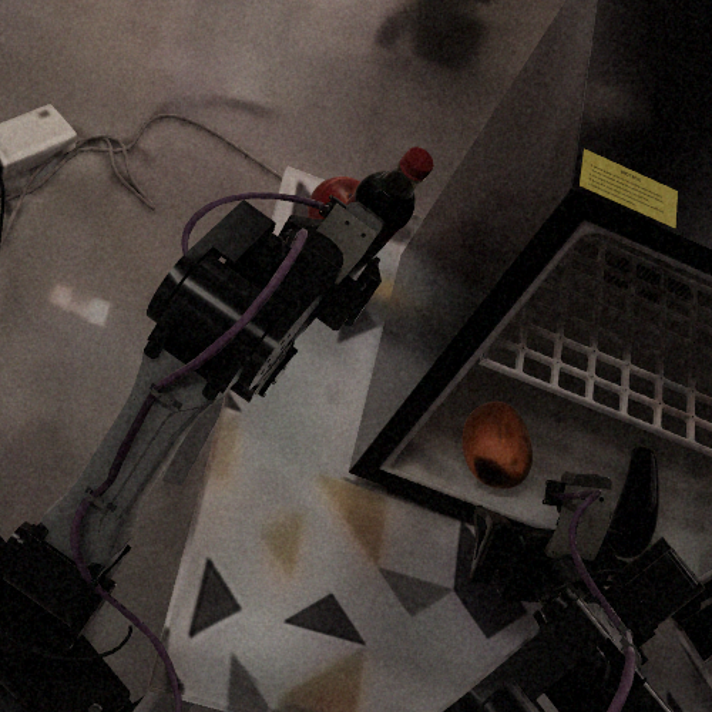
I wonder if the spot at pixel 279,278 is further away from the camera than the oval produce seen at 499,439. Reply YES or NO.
NO
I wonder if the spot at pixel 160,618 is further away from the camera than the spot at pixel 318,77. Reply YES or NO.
NO
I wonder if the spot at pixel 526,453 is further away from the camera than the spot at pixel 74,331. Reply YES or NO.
NO
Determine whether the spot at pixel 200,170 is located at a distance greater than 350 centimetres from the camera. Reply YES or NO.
NO
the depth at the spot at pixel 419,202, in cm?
Roughly 260 centimetres
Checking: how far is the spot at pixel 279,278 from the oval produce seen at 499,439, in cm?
Roughly 46 centimetres
